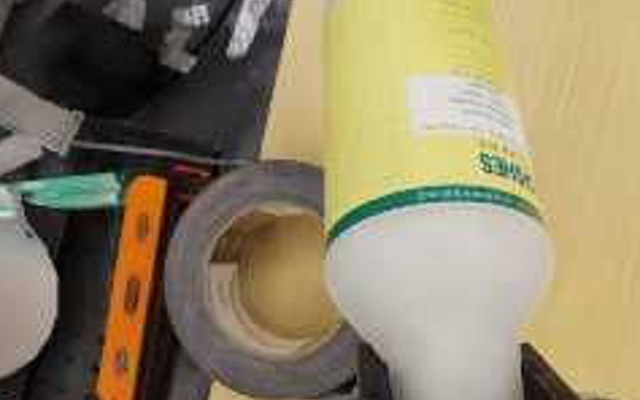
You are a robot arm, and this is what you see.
Which is closer: the dark grey tape roll at 203,222, the spot at pixel 522,390?
the spot at pixel 522,390

Does the camera see the spray bottle at 428,79 from a shorter distance than the spot at pixel 87,104? Write 1 for yes and 0 for no.
1

How far from the camera would you say the spot at pixel 130,55 is?
It's 17.7 inches away.

Along the viewing direction, how far away is the orange spirit level at 117,377?
Its depth is about 17.2 inches.

Which has the lower depth value, the spot at pixel 4,255 or the spot at pixel 565,201?
The spot at pixel 565,201 sits closer.

Less than 21 inches from the camera: is that where the spot at pixel 290,360 is? Write 1 for yes and 0 for no.
1

Report the point-to-point distance between the orange spirit level at 117,377 and the spray bottle at 428,79.
Straight line: 15.0 inches.

